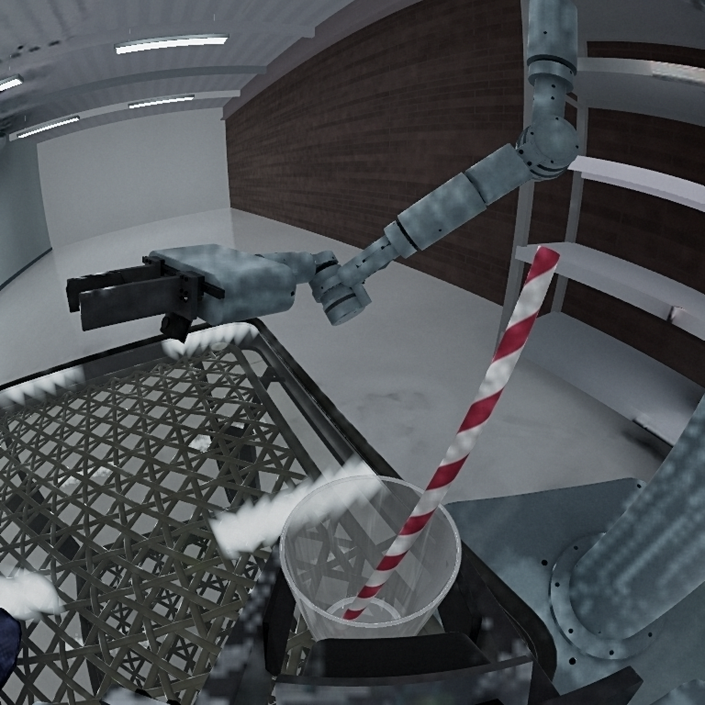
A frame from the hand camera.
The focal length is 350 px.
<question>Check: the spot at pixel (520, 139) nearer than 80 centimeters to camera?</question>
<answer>Yes.</answer>
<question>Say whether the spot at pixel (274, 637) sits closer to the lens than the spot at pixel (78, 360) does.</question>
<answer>Yes.</answer>
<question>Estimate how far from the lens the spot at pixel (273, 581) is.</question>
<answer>~9.6 centimeters.</answer>
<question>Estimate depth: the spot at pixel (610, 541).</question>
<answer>~34.1 centimeters.</answer>
